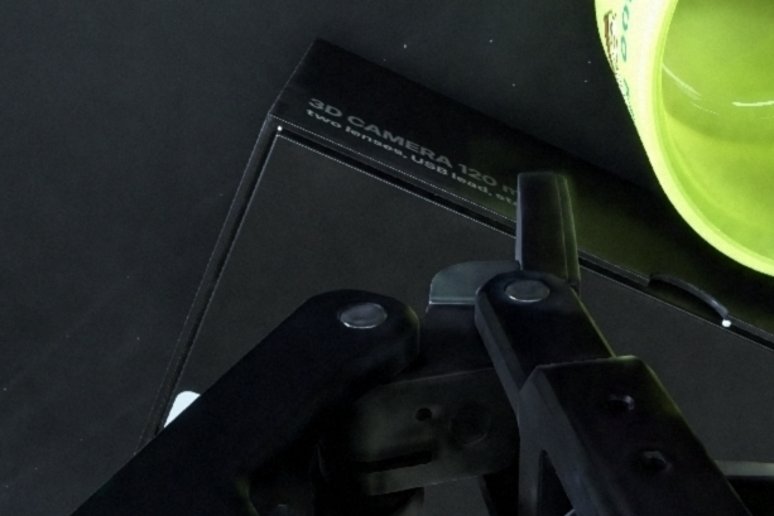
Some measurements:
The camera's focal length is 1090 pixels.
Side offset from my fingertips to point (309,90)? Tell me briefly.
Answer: 71 mm left to line up with point (309,90).
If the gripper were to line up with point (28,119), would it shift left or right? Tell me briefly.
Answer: Should be left.
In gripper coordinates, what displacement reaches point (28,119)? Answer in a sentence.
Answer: Move the gripper 157 mm left, 28 mm down and 134 mm forward.
